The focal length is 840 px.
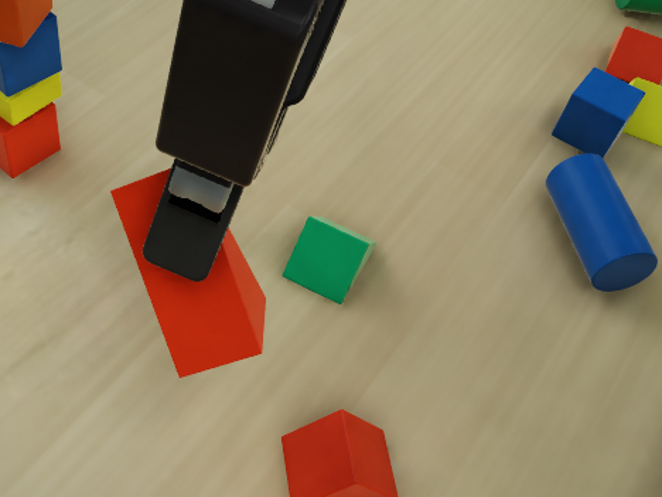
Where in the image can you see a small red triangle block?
(321,473)

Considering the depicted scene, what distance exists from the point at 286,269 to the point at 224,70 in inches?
7.43

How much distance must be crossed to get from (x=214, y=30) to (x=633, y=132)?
34.5cm

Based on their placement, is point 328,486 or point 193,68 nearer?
point 193,68

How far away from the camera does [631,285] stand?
39.6cm

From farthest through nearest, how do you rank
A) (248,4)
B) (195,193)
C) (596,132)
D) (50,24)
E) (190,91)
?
(596,132)
(50,24)
(195,193)
(190,91)
(248,4)

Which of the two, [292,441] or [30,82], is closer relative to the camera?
[292,441]

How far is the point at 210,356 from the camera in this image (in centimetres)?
26.3

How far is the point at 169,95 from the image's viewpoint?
198 millimetres

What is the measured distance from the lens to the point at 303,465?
0.309m

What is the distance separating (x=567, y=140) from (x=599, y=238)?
88 millimetres

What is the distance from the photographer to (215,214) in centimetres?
25.2

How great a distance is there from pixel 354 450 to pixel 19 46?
0.204 meters

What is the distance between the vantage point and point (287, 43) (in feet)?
0.578

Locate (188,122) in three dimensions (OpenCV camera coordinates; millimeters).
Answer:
(-35, -31, 203)

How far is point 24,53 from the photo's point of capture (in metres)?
0.341

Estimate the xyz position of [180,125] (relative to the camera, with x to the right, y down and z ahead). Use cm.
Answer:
(-3.7, -3.0, 20.5)

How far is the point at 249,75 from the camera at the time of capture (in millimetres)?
186
